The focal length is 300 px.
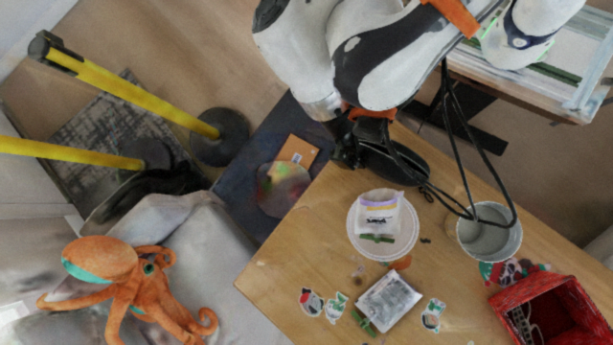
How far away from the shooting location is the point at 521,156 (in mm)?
1451

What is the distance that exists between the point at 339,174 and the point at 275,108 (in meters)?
0.694

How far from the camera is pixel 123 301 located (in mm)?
1027

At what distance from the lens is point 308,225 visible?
659 millimetres

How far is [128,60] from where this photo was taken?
1.895 m

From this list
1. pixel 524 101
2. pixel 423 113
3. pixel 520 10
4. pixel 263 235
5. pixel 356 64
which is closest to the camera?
pixel 356 64

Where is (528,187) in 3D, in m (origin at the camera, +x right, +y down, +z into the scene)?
(1.042, 0.070, 1.433)

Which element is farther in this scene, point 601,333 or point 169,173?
point 169,173

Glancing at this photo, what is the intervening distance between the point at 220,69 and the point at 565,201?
1.880 metres

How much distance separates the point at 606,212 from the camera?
136.7 centimetres

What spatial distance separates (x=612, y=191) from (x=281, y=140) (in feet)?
4.924

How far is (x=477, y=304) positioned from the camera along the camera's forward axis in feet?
1.930

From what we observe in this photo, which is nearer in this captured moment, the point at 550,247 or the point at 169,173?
the point at 550,247

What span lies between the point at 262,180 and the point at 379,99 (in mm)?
956

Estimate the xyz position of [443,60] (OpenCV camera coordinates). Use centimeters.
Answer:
(14.5, -11.7, 32.1)

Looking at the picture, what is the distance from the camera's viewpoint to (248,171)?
4.133ft

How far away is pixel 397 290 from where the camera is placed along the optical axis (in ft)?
1.946
